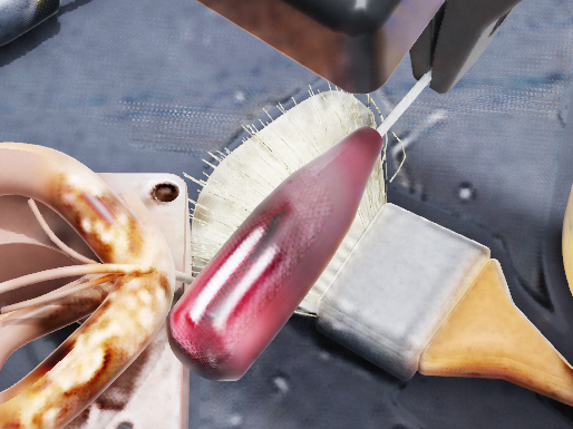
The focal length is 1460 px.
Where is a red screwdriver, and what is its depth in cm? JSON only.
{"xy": [254, 275], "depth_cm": 24.8}
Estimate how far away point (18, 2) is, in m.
0.40
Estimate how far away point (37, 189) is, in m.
0.32
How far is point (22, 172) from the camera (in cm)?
32.1
